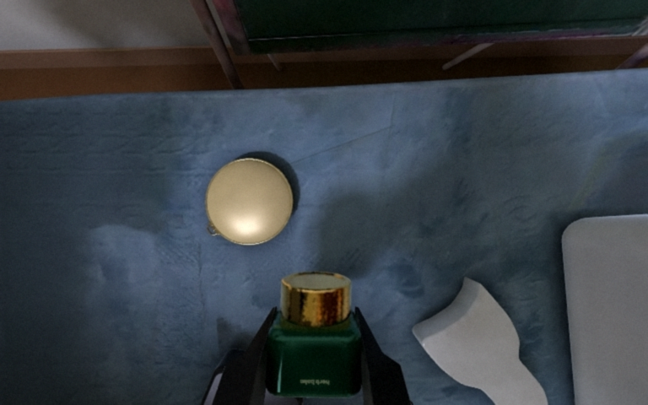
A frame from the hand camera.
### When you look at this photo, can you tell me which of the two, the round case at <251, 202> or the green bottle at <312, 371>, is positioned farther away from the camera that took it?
round case

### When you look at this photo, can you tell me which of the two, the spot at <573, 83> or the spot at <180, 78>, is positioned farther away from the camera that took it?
spot at <180, 78>

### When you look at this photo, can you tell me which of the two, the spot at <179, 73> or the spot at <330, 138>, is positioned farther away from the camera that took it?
spot at <179, 73>

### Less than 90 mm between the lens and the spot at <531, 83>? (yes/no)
No.

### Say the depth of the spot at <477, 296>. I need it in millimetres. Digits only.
160

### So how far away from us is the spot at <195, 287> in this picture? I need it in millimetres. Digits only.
177

